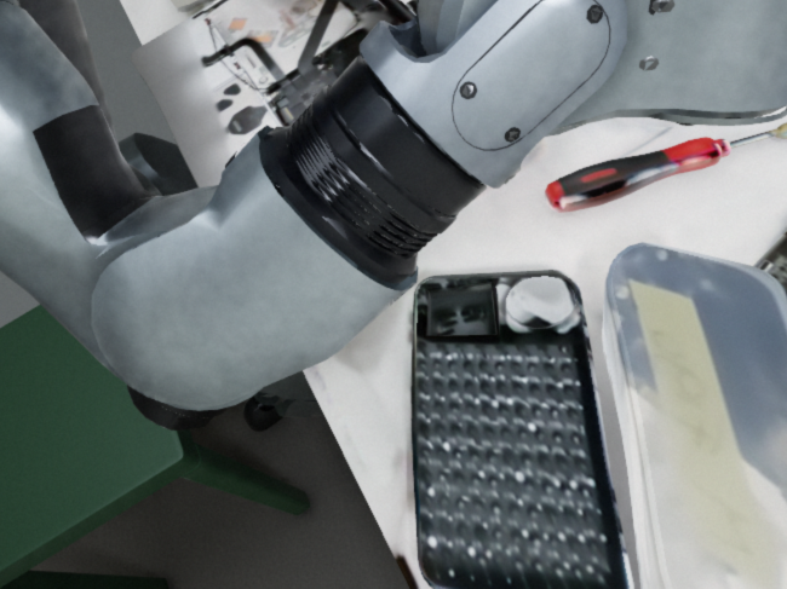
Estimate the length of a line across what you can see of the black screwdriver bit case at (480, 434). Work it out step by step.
True size ≈ 10.0 cm
Endpoints: (411, 438), (603, 428)
Apparent size = sqrt((603 - 411)^2 + (438 - 428)^2) = 192 px
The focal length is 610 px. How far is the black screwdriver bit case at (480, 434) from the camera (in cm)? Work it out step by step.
Depth = focal length * true size / apparent size = 610 * 10.0 / 192 = 31.8 cm
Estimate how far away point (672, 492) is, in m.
0.269
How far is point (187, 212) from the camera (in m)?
0.200
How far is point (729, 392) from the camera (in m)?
0.277
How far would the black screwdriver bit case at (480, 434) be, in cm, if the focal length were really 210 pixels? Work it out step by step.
Depth = focal length * true size / apparent size = 210 * 10.0 / 192 = 10.9 cm
